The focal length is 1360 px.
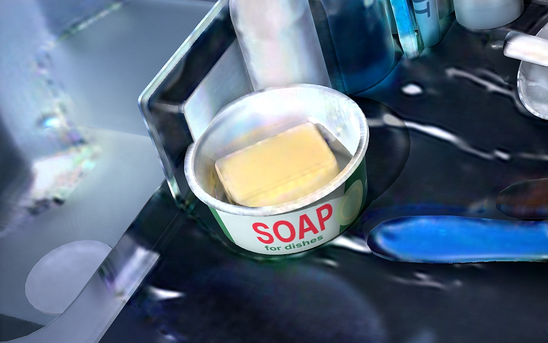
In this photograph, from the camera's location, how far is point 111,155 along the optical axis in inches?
49.83

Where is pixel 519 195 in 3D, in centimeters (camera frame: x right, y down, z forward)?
(15.1, 1.5, 83.6)

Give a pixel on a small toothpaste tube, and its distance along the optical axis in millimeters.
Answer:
(421,10), 981 millimeters

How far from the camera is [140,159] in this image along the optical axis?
1.25 m

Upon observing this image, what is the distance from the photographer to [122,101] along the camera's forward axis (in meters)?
1.25

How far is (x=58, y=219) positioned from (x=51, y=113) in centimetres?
12.9

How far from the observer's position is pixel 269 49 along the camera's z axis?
90.8cm

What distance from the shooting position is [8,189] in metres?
1.26

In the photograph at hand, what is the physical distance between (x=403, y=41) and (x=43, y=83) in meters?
0.43

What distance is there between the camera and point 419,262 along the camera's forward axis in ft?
2.79

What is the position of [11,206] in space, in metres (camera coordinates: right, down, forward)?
(-0.240, 0.032, 1.247)

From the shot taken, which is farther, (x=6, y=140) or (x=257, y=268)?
(x=6, y=140)

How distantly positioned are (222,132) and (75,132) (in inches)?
15.71

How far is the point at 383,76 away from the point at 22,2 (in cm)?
39.4

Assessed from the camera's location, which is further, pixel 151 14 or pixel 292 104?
pixel 151 14

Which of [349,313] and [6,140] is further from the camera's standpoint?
[6,140]

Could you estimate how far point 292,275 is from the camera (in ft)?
2.85

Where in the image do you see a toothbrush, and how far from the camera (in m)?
(402, 23), 0.977 m

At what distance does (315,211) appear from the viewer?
85.5 centimetres
